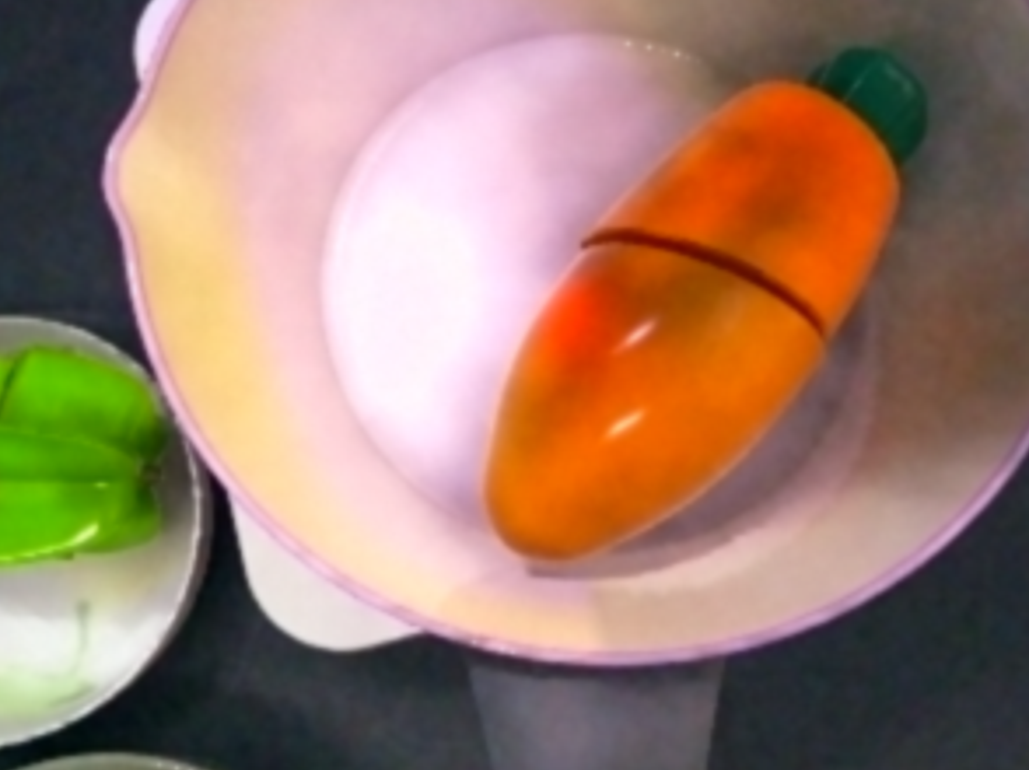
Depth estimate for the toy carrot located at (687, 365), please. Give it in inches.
3.1 in
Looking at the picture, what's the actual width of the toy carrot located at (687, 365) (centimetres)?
4.3 cm
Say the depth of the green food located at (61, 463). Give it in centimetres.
13.9 cm
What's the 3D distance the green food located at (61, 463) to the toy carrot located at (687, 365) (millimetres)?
129 mm
